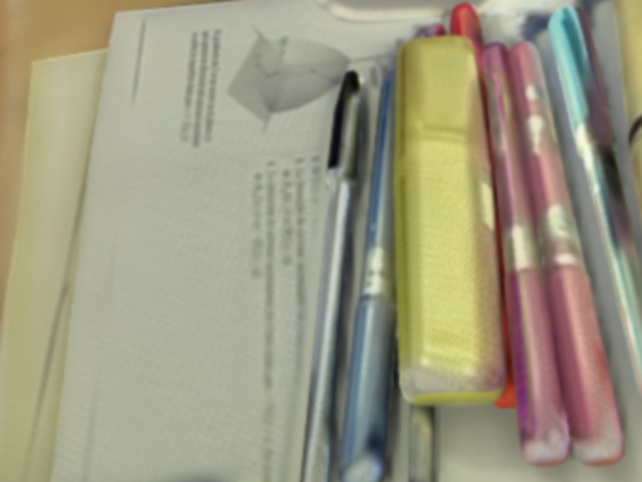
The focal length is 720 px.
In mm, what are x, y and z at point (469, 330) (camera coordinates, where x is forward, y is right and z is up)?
(181, 37, -23)

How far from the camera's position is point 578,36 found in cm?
24.1

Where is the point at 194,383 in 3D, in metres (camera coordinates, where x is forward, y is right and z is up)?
(0.203, -0.037, -0.041)

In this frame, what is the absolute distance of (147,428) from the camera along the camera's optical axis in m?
0.197

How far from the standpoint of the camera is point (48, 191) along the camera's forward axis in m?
0.252

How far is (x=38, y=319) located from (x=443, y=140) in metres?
0.137

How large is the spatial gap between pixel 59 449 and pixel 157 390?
3.2 centimetres

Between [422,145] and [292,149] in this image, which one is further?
[292,149]

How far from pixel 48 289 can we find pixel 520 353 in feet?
0.485

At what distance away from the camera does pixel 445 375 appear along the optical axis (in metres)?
0.175

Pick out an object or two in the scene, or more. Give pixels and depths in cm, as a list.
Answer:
- pink marker (539, 362): 18.2 cm
- cream paper sheet (44, 343): 21.9 cm

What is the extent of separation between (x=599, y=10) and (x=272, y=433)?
7.37 inches

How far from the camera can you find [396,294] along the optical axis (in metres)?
0.202

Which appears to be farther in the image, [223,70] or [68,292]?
[223,70]

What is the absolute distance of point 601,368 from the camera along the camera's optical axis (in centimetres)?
18.0

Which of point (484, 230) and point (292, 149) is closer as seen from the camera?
point (484, 230)

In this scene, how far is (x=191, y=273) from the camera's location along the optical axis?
224 millimetres

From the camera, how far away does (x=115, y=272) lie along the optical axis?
0.227 metres
